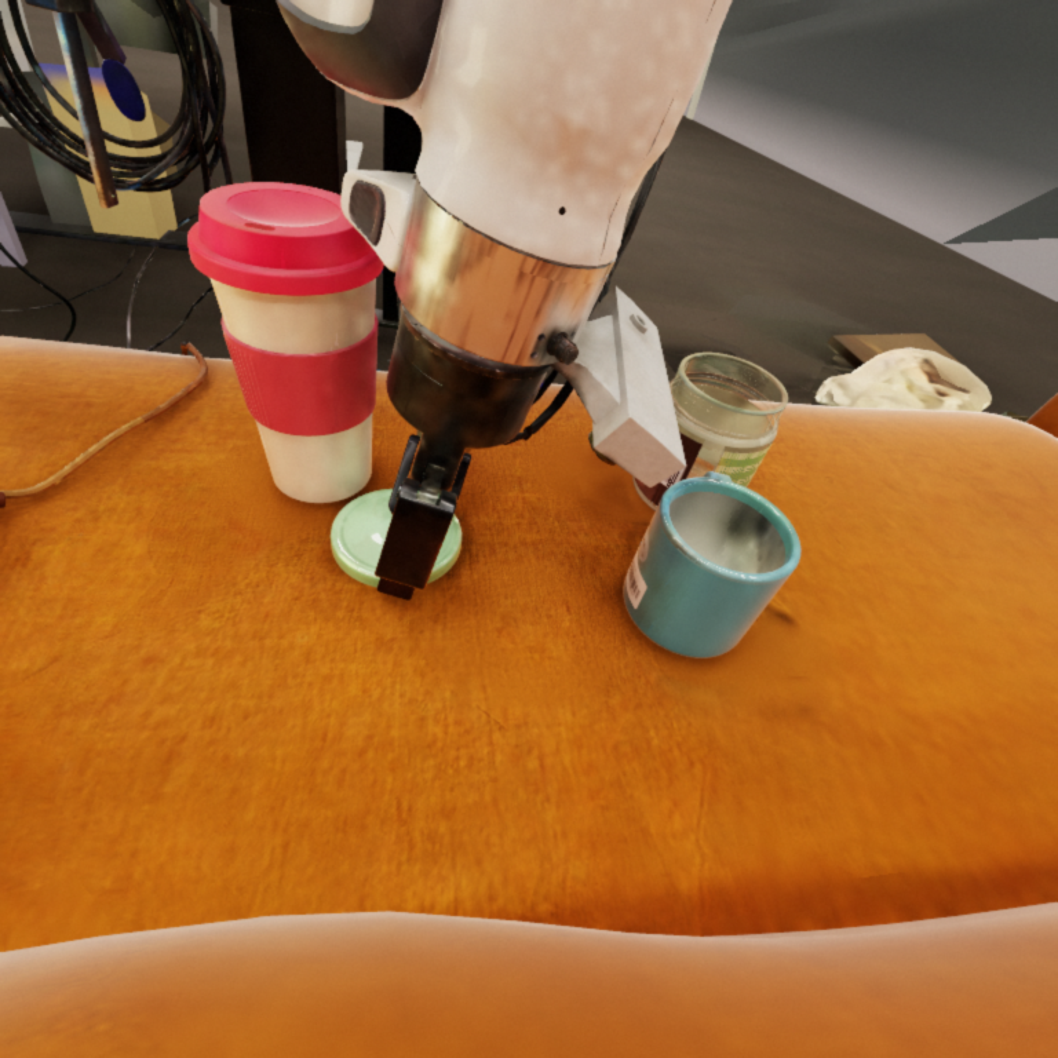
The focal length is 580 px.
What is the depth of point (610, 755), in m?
0.31
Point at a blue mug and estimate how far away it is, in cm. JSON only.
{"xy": [679, 573], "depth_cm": 32.1}
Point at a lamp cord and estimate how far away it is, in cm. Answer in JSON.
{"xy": [95, 449], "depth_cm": 38.4}
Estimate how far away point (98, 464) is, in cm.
39.7
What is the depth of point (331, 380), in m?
0.33
